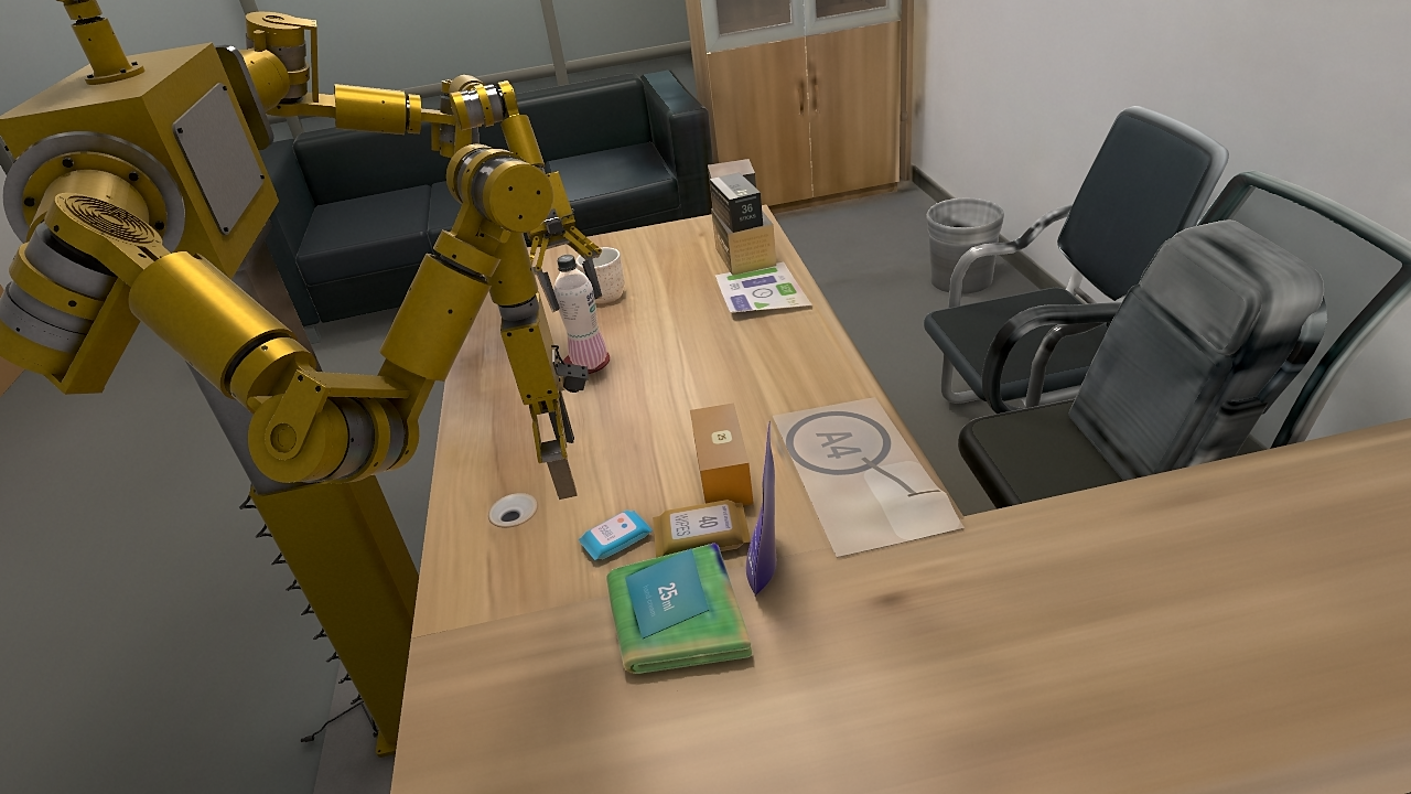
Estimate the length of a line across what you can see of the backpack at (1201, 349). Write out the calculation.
Real span ≈ 48.7 cm
Edges: (1115, 471), (1276, 244)
Apparent span = √((1276 - 1115)² + (471 - 244)²) = 278 px
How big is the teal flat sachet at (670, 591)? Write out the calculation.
Real span ≈ 9.2 cm
Edges: (634, 607), (699, 579)
Apparent span = √((699 - 634)² + (607 - 579)²) = 71 px
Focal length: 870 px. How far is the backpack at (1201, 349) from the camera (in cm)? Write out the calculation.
Distance from the camera = focal length · real span / apparent span = 870 · 48.7 / 278 = 152.4 cm
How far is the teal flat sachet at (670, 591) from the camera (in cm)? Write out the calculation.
Distance from the camera = focal length · real span / apparent span = 870 · 9.2 / 71 = 112.7 cm
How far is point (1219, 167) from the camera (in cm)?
189.2
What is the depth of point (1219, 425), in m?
1.508
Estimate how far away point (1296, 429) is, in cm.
146.2
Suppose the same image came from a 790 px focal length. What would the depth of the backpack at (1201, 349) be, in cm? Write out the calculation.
Distance from the camera = focal length · real span / apparent span = 790 · 48.7 / 278 = 138.4 cm
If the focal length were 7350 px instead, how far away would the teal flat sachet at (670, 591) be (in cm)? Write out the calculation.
Distance from the camera = focal length · real span / apparent span = 7350 · 9.2 / 71 = 952.4 cm
